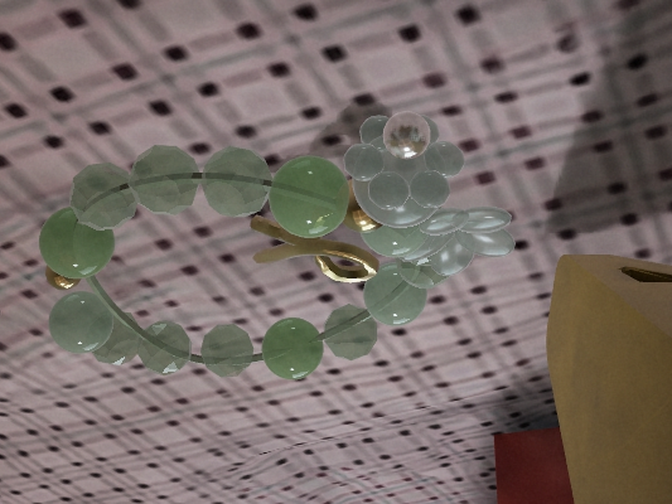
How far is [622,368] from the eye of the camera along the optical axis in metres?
0.080

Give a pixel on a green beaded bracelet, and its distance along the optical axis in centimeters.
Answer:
[393,194], 8.1 centimeters

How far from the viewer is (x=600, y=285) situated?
0.086 m

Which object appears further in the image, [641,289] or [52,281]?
[52,281]

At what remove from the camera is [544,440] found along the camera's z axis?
0.149 metres

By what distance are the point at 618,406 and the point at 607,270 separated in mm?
15

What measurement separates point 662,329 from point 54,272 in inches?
2.70

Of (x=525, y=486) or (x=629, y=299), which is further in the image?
(x=525, y=486)

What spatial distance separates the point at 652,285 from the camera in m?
0.084

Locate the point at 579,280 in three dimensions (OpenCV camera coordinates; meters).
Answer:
(0.025, 0.003, 0.093)

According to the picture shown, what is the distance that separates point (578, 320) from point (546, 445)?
0.201 feet

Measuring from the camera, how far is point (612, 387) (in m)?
0.083

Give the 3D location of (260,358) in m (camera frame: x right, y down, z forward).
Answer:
(-0.010, 0.015, 0.124)

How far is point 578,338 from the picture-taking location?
0.094 meters

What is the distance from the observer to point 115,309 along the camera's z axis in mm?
116

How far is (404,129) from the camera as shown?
0.080 m

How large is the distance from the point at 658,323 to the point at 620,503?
0.063 feet
